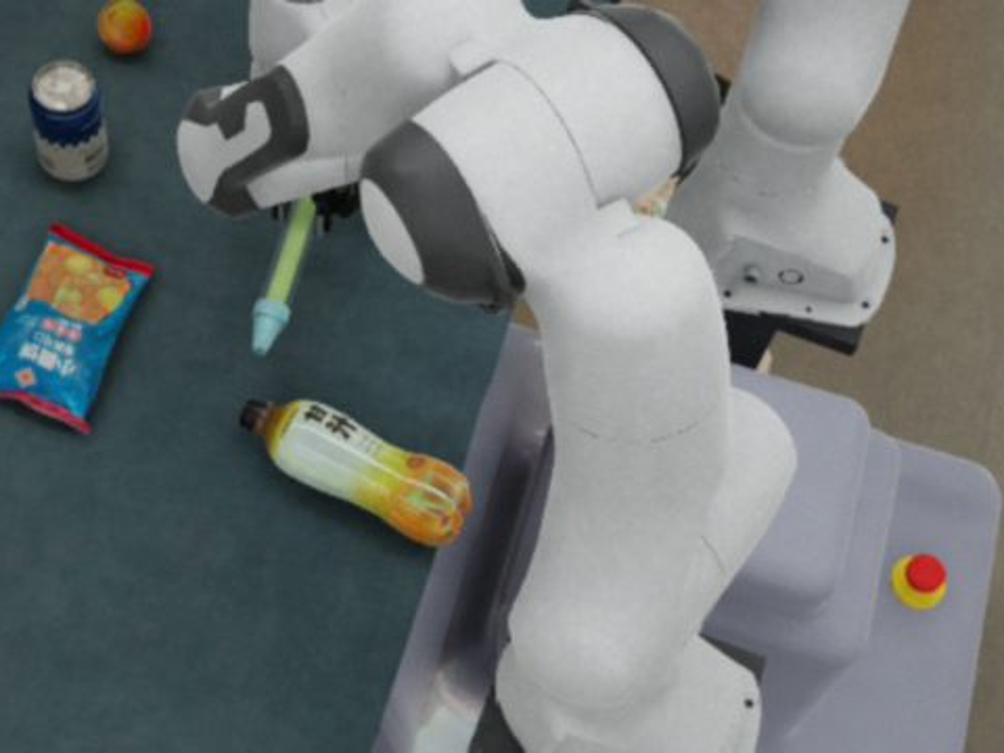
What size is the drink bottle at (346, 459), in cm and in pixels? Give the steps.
Real size ≈ 19.8 cm
Endpoints: (261, 417), (462, 517)
Size in the image = √((462 − 261)² + (517 − 417)²) = 225 px
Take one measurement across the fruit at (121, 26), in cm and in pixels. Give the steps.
Real size ≈ 5.1 cm
Endpoints: (98, 26), (150, 26)
Size in the image = 150 − 98 = 52 px
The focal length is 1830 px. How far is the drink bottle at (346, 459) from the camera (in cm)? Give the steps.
Distance = focal length × real size ÷ size in the image = 1830 × 19.8 ÷ 225 = 161.0 cm
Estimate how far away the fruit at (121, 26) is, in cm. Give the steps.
Distance = focal length × real size ÷ size in the image = 1830 × 5.1 ÷ 52 = 179.5 cm
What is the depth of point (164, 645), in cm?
154.5
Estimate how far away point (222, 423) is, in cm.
164.5
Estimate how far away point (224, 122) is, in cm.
129.6
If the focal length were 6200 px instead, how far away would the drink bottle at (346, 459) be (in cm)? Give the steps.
Distance = focal length × real size ÷ size in the image = 6200 × 19.8 ÷ 225 = 545.6 cm
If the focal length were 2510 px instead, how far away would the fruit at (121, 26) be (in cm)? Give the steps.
Distance = focal length × real size ÷ size in the image = 2510 × 5.1 ÷ 52 = 246.2 cm
